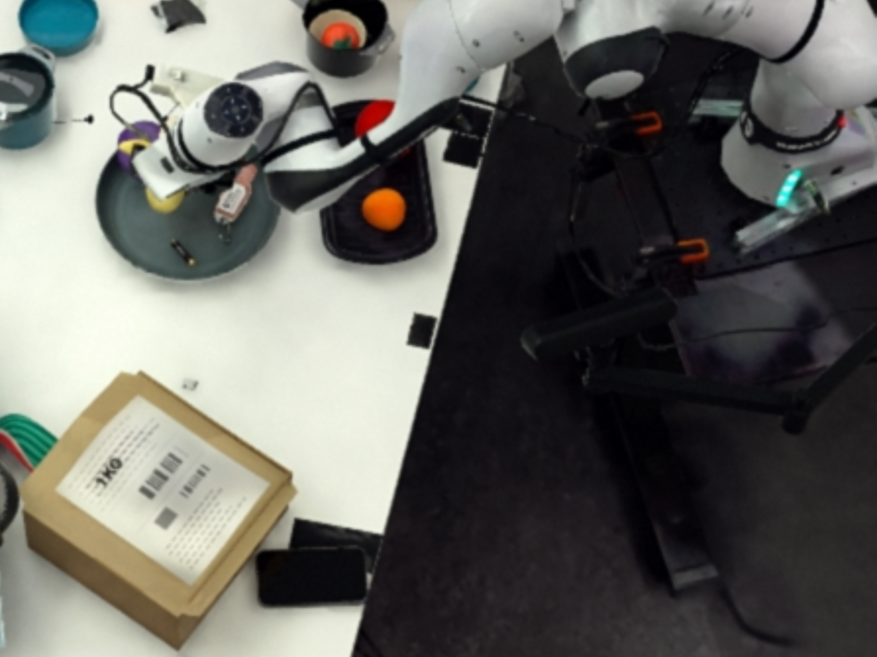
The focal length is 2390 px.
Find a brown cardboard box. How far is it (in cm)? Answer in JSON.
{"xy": [165, 534], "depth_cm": 289.2}
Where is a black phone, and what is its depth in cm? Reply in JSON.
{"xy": [285, 571], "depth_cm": 297.8}
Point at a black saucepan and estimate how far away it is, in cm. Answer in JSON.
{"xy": [365, 2], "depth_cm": 333.3}
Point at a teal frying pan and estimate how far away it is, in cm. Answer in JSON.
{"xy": [46, 26], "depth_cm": 337.2}
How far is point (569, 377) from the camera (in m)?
3.98
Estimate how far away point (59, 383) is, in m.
3.11
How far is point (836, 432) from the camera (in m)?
3.94
